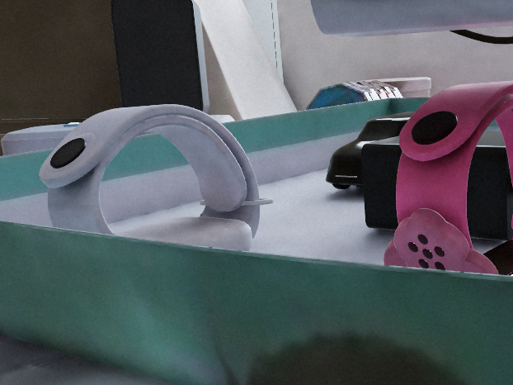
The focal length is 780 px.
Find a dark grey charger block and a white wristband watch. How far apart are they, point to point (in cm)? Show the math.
Dark grey charger block: pixel (151, 48), depth ≈ 41.3 cm
White wristband watch: pixel (85, 158), depth ≈ 19.0 cm
Gap in the image plane ≈ 10.0 cm
Depth gap = 41.3 − 19.0 = 22.3 cm
Distance = √(gap in the image plane² + depth gap²) = √(10.0² + 22.3²) = 24.4 cm
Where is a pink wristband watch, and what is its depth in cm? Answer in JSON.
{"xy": [440, 168], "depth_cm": 14.7}
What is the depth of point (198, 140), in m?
0.224
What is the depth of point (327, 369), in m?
0.124
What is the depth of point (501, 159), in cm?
22.5
